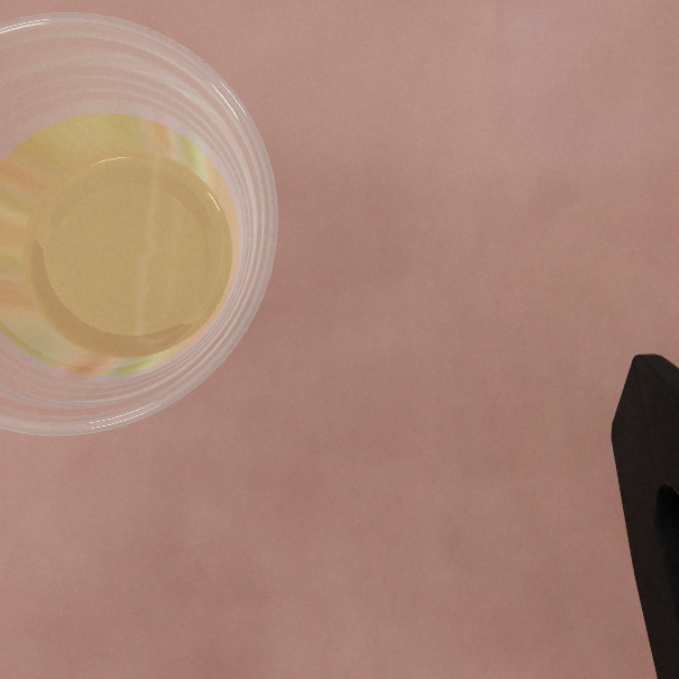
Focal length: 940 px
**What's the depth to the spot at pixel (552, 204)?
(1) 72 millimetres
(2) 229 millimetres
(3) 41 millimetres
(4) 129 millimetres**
2

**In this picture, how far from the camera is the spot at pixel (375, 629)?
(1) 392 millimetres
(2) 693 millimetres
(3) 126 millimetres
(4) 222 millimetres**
4

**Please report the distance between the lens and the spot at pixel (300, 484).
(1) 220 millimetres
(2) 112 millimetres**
1

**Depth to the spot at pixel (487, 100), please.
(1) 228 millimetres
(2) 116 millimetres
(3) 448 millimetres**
1

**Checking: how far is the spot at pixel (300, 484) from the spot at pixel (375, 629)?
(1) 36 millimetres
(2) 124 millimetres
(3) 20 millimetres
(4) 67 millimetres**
1

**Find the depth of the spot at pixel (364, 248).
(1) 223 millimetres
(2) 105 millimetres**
1

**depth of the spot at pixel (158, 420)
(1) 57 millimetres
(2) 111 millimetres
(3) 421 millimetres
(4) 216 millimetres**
4

